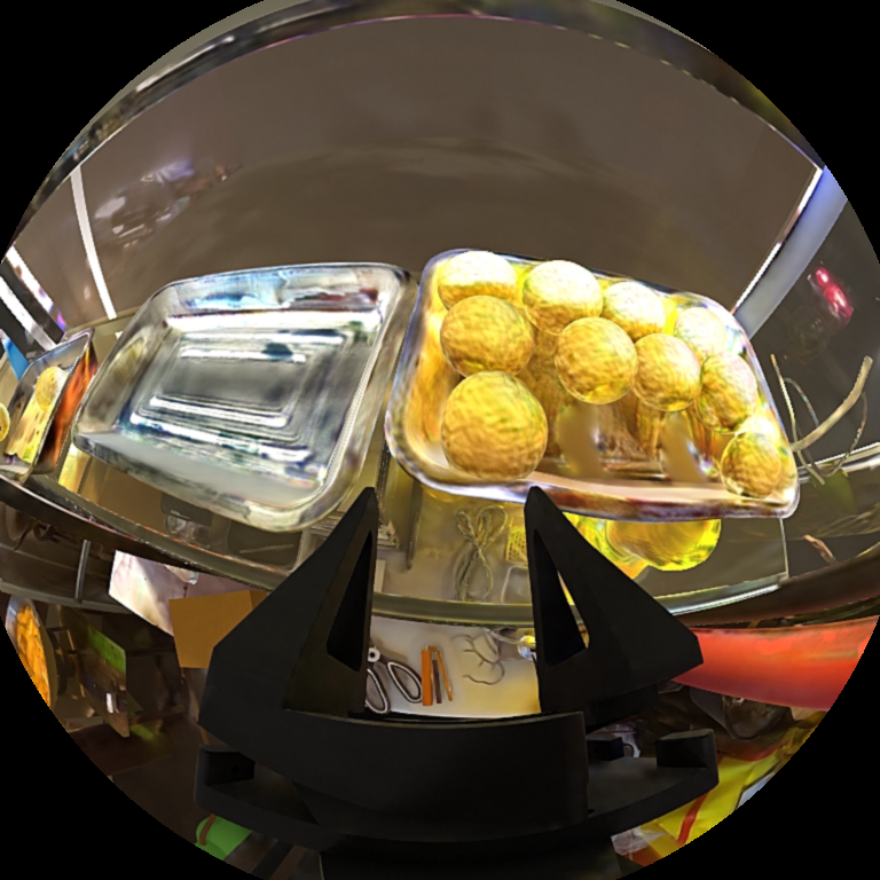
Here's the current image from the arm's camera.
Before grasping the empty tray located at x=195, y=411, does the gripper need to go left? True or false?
True.

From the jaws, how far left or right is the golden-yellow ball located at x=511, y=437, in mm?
26 mm to the right.

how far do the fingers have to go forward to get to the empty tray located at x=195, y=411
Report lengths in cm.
Around 9.5 cm to go.

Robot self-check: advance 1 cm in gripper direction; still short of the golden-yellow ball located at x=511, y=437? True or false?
True.

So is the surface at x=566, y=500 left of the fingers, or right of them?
Hmm, right.

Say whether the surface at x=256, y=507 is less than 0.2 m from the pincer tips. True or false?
True.

